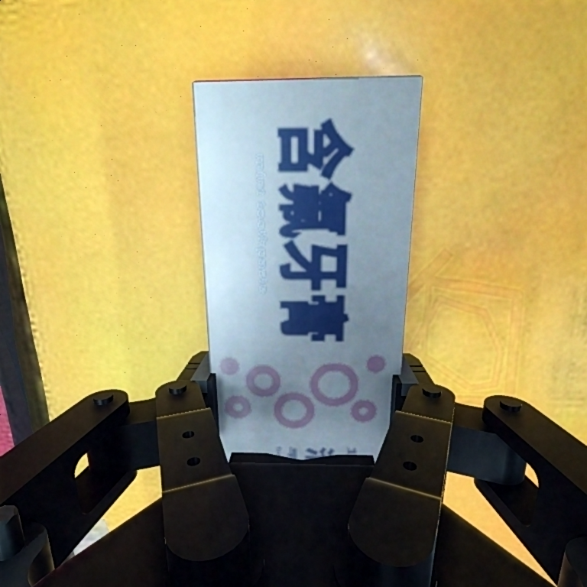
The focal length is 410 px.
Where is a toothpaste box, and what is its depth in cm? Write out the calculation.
Pixel: (332, 309)
Endpoints: (204, 273), (408, 268)
Apparent span = √((408 - 204)² + (273 - 268)²) = 204 px
Real span ≈ 5.8 cm
Depth = focal length × real span / apparent span = 410 × 5.8 / 204 = 11.7 cm
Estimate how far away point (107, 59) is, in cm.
14.4
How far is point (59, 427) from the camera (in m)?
0.096
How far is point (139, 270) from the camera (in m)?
0.164
